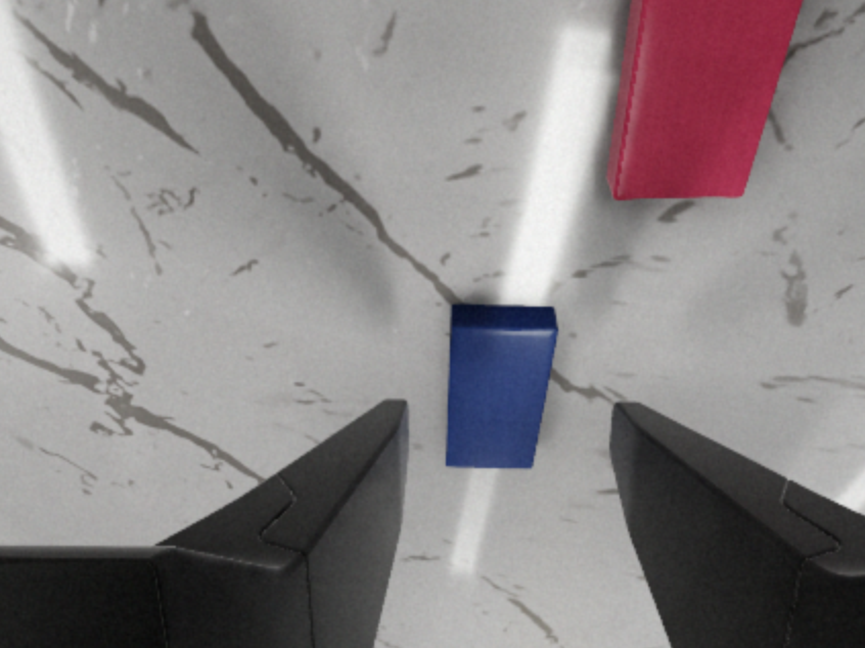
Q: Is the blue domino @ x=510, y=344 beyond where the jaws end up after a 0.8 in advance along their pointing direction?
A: no
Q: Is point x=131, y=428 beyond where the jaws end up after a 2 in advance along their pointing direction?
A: no
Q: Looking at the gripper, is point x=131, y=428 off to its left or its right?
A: left
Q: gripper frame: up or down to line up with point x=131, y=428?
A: down
